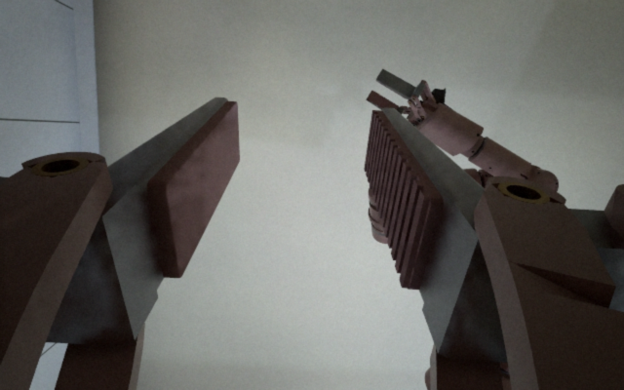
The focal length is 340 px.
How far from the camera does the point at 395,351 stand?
1630mm

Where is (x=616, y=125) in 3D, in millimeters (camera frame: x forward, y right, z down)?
(1446, 1282, -293)

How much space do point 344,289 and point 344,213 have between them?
357 mm

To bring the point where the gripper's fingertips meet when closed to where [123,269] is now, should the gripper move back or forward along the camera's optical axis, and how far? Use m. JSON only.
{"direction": "back", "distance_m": 0.061}

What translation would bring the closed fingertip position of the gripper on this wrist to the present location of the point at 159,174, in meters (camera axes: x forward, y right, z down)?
(-0.052, -0.022, 0.015)

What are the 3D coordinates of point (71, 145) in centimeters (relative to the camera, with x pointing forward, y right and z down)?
(138.1, -96.5, -19.8)

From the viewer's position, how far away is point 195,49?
1.380 m

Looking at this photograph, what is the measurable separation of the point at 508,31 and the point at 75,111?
5.813ft

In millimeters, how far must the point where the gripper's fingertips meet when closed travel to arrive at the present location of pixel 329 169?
1368

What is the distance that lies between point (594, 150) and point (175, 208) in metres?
1.876

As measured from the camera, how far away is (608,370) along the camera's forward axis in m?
0.022

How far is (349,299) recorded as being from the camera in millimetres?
1580

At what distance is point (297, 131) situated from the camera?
4.728 ft

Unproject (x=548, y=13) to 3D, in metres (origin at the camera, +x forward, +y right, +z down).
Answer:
(1.365, 0.939, -0.722)

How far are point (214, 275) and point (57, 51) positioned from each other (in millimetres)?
1066

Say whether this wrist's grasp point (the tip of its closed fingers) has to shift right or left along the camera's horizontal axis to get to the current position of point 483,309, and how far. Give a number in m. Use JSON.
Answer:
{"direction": "right", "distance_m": 0.026}

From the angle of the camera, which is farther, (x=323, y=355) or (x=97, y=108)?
(x=323, y=355)

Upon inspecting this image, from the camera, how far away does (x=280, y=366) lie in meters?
1.639

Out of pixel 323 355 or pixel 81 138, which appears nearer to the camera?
pixel 81 138

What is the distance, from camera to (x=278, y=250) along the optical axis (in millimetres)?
1535

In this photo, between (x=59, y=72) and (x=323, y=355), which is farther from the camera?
(x=323, y=355)

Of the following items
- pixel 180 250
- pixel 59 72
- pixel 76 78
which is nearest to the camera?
pixel 180 250

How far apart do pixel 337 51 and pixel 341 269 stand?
0.932 meters

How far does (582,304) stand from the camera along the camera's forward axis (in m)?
0.027

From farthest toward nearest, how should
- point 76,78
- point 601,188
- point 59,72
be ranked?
point 601,188, point 76,78, point 59,72

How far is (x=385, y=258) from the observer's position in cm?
154.6

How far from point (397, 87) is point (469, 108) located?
104.9 cm
